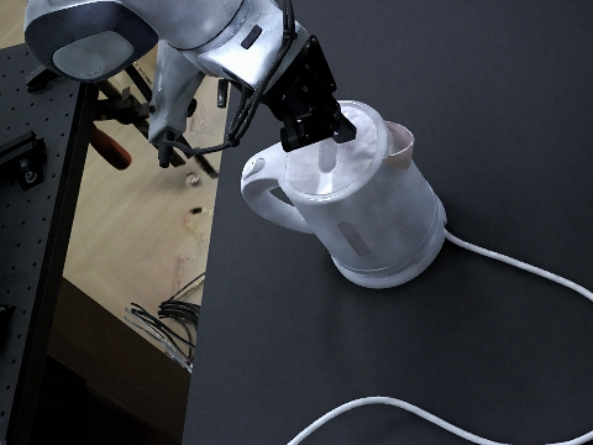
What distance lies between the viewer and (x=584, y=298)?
3.673ft

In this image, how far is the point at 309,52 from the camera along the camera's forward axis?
3.421 ft

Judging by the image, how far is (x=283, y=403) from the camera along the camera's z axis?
3.949 feet

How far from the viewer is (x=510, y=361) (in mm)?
1120

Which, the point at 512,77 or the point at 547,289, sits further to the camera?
the point at 512,77

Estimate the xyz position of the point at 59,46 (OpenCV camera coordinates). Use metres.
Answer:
(-0.190, -0.141, 0.886)

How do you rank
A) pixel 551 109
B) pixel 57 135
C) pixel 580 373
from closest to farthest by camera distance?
1. pixel 580 373
2. pixel 551 109
3. pixel 57 135

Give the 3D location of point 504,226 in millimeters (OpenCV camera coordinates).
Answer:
(225, 5, 1197)

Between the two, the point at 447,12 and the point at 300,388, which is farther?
the point at 447,12

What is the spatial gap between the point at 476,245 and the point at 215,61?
42.1cm

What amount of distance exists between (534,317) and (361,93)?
386mm

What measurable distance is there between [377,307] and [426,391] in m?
0.118

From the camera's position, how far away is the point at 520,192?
1210mm

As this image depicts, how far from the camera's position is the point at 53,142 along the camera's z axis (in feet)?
4.458

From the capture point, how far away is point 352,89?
1380mm

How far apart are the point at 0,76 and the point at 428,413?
74.8 cm

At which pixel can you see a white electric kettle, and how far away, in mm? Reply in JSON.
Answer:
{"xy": [391, 218], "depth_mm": 1129}

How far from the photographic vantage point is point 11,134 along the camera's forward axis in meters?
1.401
